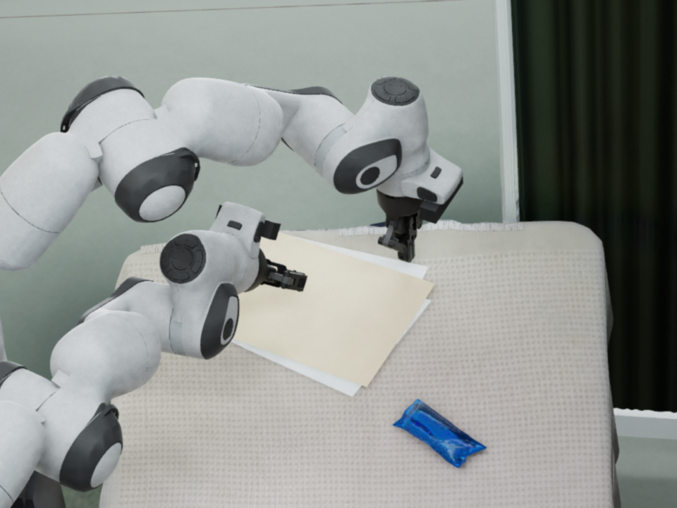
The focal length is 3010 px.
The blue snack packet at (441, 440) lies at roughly 427 cm from the camera.
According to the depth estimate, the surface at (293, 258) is 455 cm from the camera.
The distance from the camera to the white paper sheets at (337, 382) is 438 cm.
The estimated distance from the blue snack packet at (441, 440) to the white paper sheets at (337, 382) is 20 cm.
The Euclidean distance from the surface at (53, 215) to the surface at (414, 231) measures 71 cm.
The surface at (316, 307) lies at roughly 448 cm from the camera.
